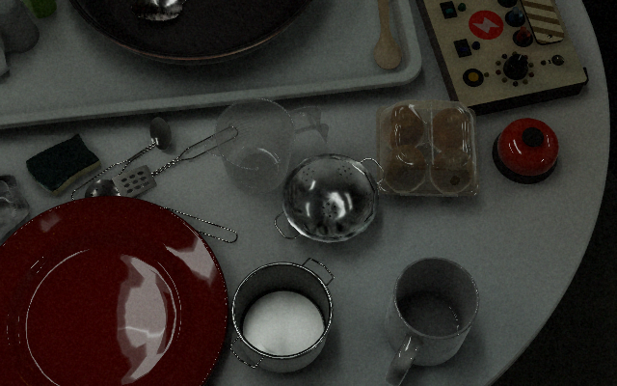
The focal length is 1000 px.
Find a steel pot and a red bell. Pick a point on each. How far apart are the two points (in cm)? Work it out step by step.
Steel pot: pixel (274, 304), depth ≈ 102.9 cm
Red bell: pixel (534, 151), depth ≈ 106.6 cm
Offset across the image ≈ 31.7 cm
Depth offset = 106.6 - 102.9 = 3.7 cm
Total distance = sqrt(offset across the image^2 + depth offset^2) = sqrt(31.7^2 + 3.7^2) = 31.9 cm
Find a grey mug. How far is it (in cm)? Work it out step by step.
Position in the image: (415, 334)
Opposite edges: (386, 312), (466, 335)
Size in the image = sqrt((466 - 386)^2 + (335 - 312)^2) = 83 px
Actual size ≈ 8.1 cm
Distance = focal length * actual size / size in the image = 1000 * 8.1 / 83 = 97.6 cm
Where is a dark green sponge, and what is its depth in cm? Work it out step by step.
Position in the image: (74, 151)
Opposite edges: (35, 181), (86, 147)
Size in the image = sqrt((86 - 35)^2 + (181 - 147)^2) = 61 px
Actual size ≈ 6.5 cm
Distance = focal length * actual size / size in the image = 1000 * 6.5 / 61 = 106.6 cm
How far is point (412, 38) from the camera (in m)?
1.13
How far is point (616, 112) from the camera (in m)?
1.44
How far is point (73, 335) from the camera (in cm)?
100.9
